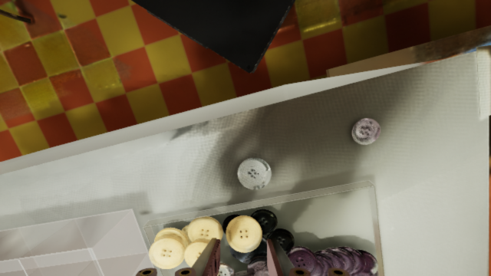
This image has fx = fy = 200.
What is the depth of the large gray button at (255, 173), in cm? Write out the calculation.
Physical size ≈ 2.7 cm
Endpoints: (237, 173), (271, 173)
Apparent size = 271 − 237 = 34 px
Distance = focal length × physical size ÷ apparent size = 200 × 2.7 ÷ 34 = 15.9 cm
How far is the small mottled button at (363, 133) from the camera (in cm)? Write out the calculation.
Physical size ≈ 2.0 cm
Endpoints: (356, 141), (376, 121)
Apparent size = √((376 − 356)² + (141 − 121)²) = 28 px
Distance = focal length × physical size ÷ apparent size = 200 × 2.0 ÷ 28 = 14.3 cm
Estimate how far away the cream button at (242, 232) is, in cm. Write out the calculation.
Physical size ≈ 2.9 cm
Endpoints: (231, 220), (256, 246)
Apparent size = √((256 − 231)² + (246 − 220)²) = 36 px
Distance = focal length × physical size ÷ apparent size = 200 × 2.9 ÷ 36 = 16.1 cm
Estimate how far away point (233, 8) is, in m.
0.757
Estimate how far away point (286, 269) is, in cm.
11.0
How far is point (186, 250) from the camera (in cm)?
17.0
